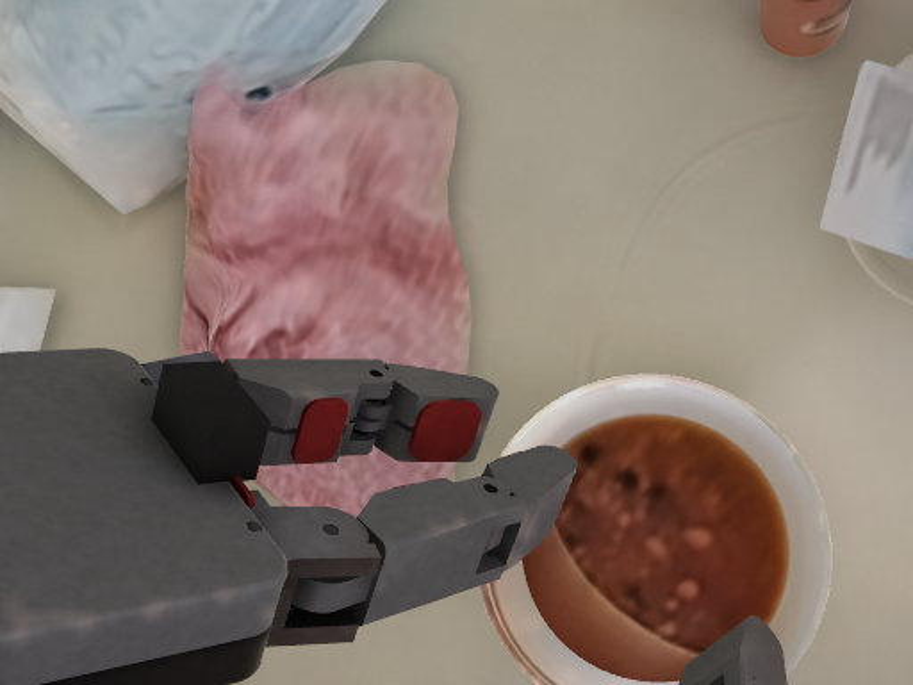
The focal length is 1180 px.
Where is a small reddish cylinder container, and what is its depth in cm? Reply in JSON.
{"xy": [821, 29], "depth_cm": 54.7}
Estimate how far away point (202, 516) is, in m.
0.38
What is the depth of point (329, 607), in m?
0.40
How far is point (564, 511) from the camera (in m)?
0.54
